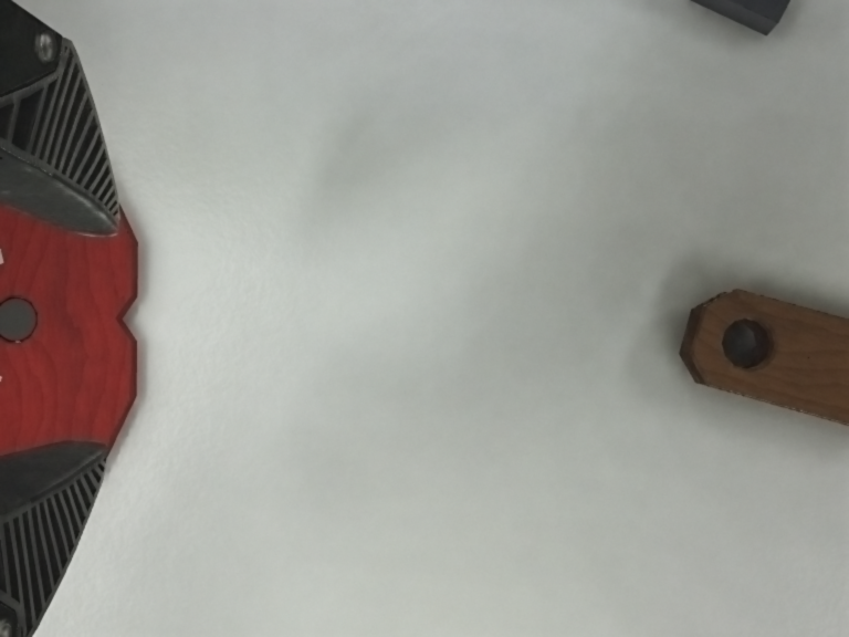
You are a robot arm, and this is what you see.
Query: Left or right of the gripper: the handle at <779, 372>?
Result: right
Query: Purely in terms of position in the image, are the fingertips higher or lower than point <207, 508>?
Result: higher
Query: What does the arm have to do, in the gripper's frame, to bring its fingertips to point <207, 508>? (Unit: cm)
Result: 0.7 centimetres to the right, 5.1 centimetres down, 5.7 centimetres forward
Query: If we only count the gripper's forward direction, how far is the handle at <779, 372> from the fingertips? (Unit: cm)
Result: 4.2 centimetres
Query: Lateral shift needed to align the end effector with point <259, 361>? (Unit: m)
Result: 0.023 metres to the right
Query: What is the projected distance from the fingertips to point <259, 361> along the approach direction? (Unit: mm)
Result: 57 millimetres
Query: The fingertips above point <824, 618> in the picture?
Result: yes
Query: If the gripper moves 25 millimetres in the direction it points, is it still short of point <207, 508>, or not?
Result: yes
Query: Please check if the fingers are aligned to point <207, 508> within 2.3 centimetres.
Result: no
